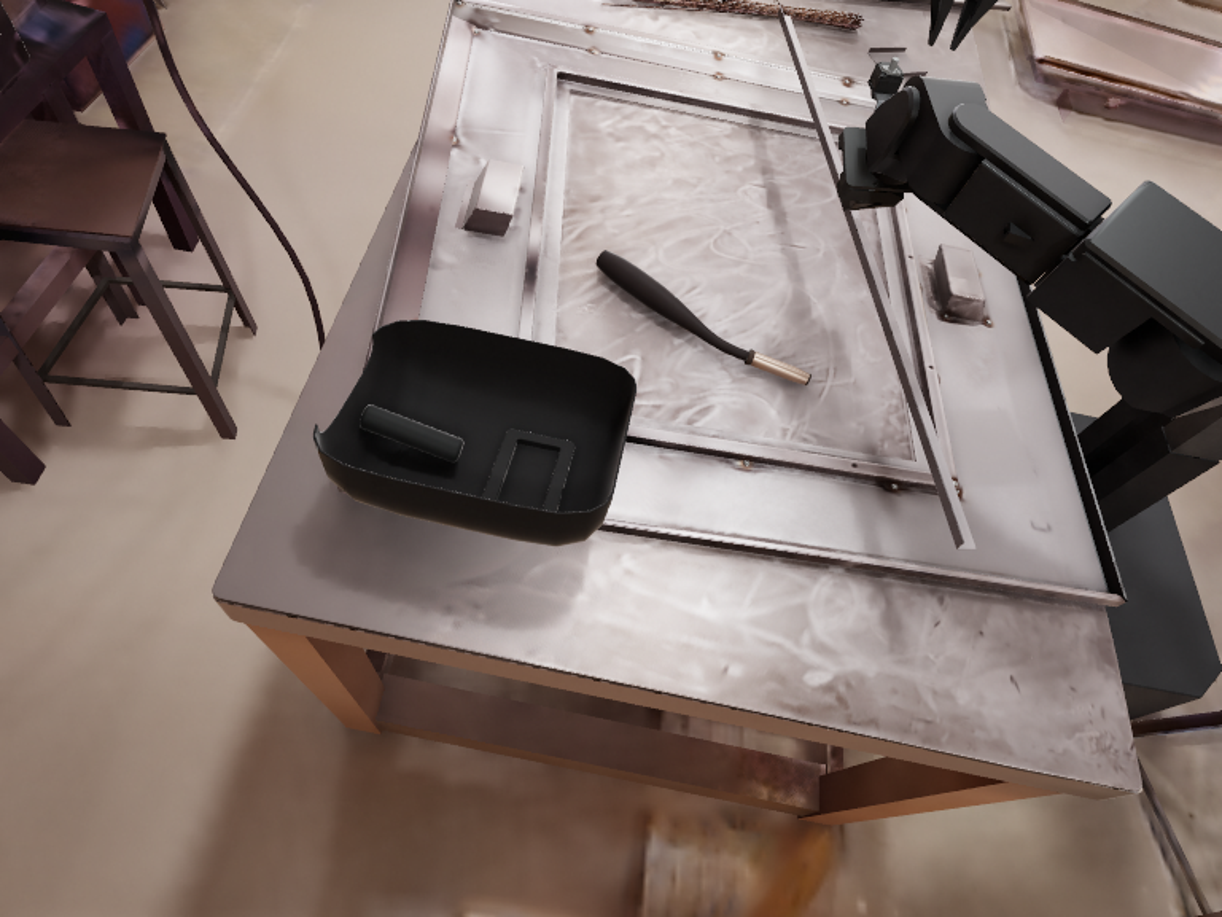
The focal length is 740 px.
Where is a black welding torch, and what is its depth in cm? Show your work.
Position in the image: (680, 314)
Edges: (596, 258), (797, 383)
Size in the image = sqrt((797 - 596)^2 + (383 - 258)^2) = 237 px
Physical size: about 29.4 cm
Depth = focal length * physical size / size in the image = 740 * 29.4 / 237 = 91.8 cm
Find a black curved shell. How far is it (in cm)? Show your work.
Position in the image: (467, 446)
Edges: (345, 401), (620, 461)
Size in the image = sqrt((620 - 345)^2 + (461 - 401)^2) = 281 px
Physical size: about 27.3 cm
Depth = focal length * physical size / size in the image = 740 * 27.3 / 281 = 71.9 cm
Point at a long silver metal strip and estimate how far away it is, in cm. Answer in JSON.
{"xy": [931, 449], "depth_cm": 68.7}
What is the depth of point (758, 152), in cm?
114.2
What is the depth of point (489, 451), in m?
0.768
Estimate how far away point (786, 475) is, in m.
0.824
